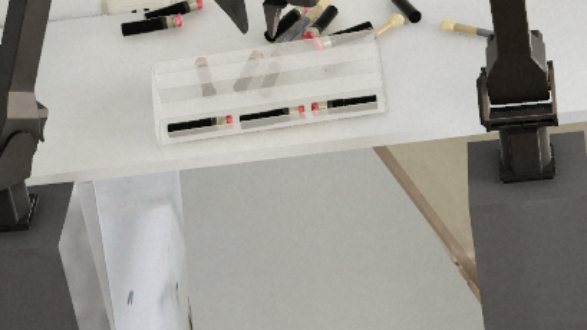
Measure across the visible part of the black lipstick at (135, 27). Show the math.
Real span ≈ 3.9 cm
Edge pixels: (122, 30), (150, 25)
Span in pixels = √((150 - 122)² + (30 - 25)²) = 28 px
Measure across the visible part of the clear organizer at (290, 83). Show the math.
Real span ≈ 28.9 cm
Edge pixels: (152, 105), (383, 71)
Span in pixels = √((383 - 152)² + (105 - 71)²) = 233 px
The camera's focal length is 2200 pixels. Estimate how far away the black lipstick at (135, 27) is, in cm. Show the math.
Distance from the camera = focal length · real span / span in pixels = 2200 · 3.9 / 28 = 306.4 cm
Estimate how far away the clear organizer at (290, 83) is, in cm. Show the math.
Distance from the camera = focal length · real span / span in pixels = 2200 · 28.9 / 233 = 272.9 cm
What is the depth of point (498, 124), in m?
2.513
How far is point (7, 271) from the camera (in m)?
2.577
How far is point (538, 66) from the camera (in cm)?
247.2
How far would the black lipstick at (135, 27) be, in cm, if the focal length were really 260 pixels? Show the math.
Distance from the camera = focal length · real span / span in pixels = 260 · 3.9 / 28 = 36.2 cm
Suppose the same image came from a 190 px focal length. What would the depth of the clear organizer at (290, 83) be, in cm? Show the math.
Distance from the camera = focal length · real span / span in pixels = 190 · 28.9 / 233 = 23.6 cm
